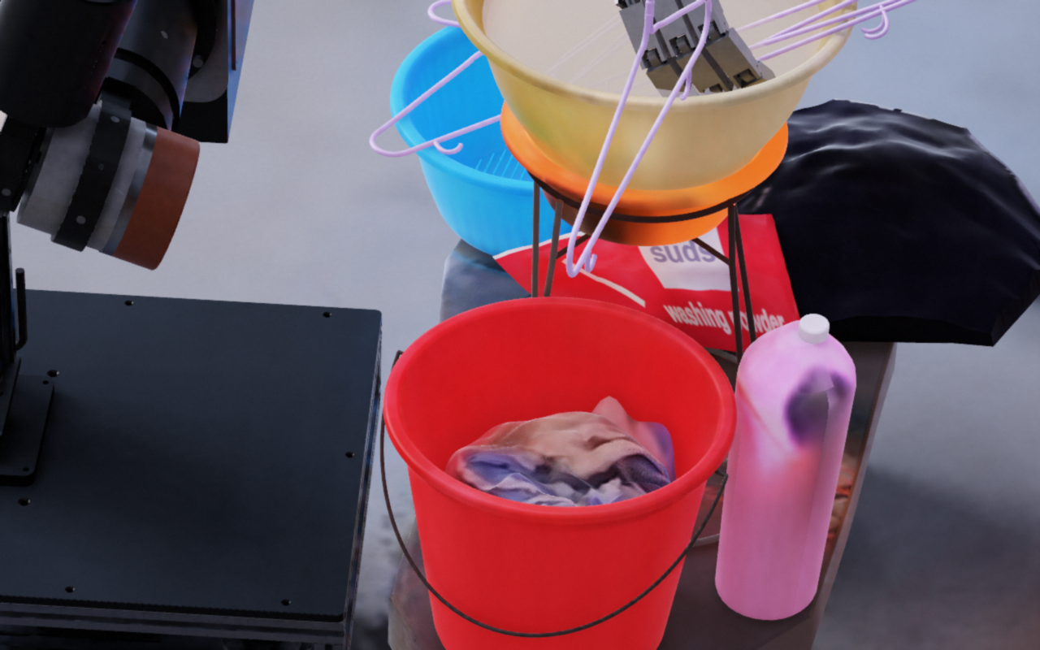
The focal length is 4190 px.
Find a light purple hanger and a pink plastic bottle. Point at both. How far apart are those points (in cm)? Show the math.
Light purple hanger: pixel (818, 36), depth ≈ 401.8 cm
Pink plastic bottle: pixel (758, 570), depth ≈ 416.2 cm
Offset across the image ≈ 52.4 cm
Depth offset = 416.2 − 401.8 = 14.4 cm
Total distance = √(offset across the image² + depth offset²) = √(52.4² + 14.4²) = 54.3 cm
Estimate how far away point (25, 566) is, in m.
4.291
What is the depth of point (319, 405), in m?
4.517
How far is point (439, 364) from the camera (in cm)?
410.8
